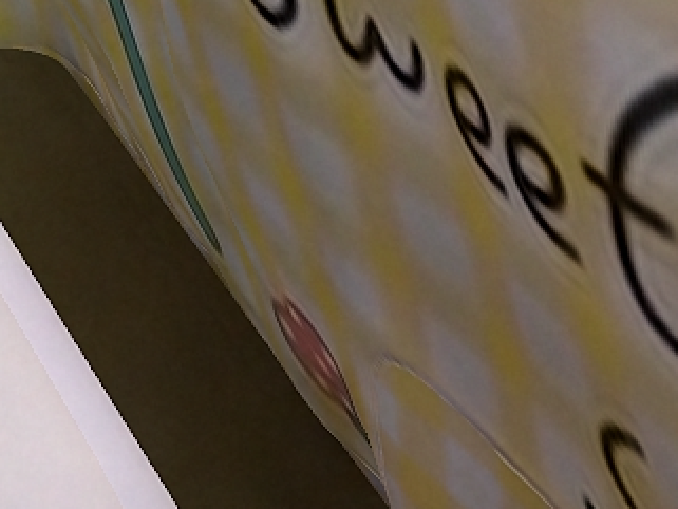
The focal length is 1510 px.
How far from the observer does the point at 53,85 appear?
70.9 centimetres

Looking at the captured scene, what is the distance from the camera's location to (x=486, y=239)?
0.289 meters

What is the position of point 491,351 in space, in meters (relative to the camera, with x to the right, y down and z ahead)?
(0.032, 0.021, 0.321)

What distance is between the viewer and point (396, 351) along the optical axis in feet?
1.197

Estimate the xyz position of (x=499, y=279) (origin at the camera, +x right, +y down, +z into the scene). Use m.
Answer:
(0.031, 0.005, 0.294)

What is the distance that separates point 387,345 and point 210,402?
169mm

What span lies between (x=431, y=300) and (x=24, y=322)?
23.3 cm

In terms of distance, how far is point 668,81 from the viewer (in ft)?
0.648

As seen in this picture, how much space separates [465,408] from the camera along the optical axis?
349 mm

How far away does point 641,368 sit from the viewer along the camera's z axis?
245 mm

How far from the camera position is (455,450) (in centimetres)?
36.6

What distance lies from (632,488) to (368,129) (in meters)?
0.090

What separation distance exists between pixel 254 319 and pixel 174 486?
0.231 ft

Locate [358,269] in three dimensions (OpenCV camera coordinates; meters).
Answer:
(0.005, 0.003, 0.358)

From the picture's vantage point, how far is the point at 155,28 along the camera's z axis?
45.9 centimetres

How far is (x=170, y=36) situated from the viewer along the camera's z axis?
409 millimetres
